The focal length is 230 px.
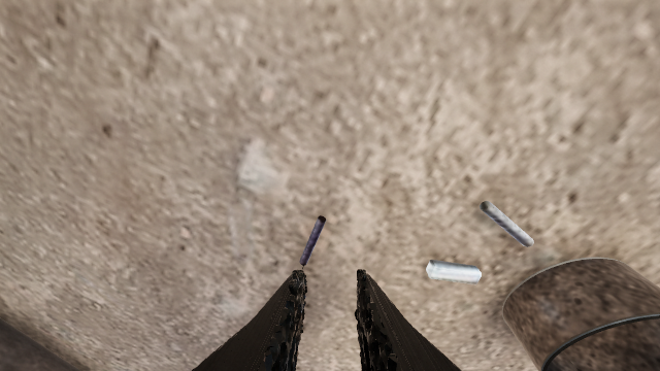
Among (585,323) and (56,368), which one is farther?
(56,368)

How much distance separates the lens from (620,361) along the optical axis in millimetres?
111

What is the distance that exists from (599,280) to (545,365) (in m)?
0.041

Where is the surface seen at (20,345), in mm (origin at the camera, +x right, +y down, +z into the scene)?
(-188, 97, 140)

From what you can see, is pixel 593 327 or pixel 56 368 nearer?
pixel 593 327

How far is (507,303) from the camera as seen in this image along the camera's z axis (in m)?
0.115

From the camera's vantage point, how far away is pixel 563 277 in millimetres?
99

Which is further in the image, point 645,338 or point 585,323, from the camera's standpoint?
point 645,338

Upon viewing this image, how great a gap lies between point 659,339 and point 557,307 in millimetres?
58

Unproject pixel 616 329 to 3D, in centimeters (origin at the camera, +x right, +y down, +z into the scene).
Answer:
(14.5, 7.3, 11.6)

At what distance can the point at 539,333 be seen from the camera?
3.85 inches

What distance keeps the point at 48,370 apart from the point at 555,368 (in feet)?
0.948

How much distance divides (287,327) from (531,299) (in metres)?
0.112

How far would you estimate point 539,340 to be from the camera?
0.097 metres

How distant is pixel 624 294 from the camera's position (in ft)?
0.285

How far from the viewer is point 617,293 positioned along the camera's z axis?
8.8cm

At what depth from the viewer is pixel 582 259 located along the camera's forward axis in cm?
10.2
